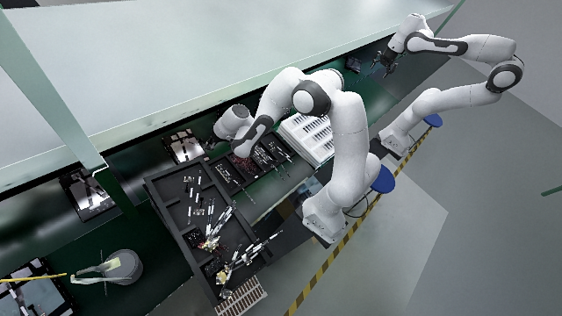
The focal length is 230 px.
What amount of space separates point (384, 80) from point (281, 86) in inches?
76.27

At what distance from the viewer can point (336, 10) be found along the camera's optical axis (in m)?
1.65

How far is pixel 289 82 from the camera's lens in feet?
2.36

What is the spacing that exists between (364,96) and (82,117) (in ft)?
6.32

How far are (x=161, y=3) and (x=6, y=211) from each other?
41.29 inches

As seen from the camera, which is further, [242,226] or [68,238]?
[68,238]

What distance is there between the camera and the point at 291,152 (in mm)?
1383

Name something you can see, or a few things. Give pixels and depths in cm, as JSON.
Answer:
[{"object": "flat rectangular electronics", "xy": [82, 200], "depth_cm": 93.9}, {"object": "black parts tray", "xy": [226, 162], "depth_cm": 123.2}, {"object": "white tray", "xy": [313, 142], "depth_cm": 137.9}]

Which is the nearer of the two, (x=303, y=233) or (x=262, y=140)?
(x=303, y=233)

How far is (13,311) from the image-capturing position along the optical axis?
2.302ft

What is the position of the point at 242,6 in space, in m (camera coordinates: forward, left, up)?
(1.268, 0.209, 0.830)

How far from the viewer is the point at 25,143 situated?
0.56 metres

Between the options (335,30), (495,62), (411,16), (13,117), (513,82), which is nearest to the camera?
(13,117)

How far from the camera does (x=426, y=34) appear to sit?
108.9 cm

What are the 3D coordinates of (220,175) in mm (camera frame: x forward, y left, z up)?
(1181, 307, -92)

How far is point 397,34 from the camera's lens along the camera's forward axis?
1.21 meters

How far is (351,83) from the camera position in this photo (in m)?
2.11

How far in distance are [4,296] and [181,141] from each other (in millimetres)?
792
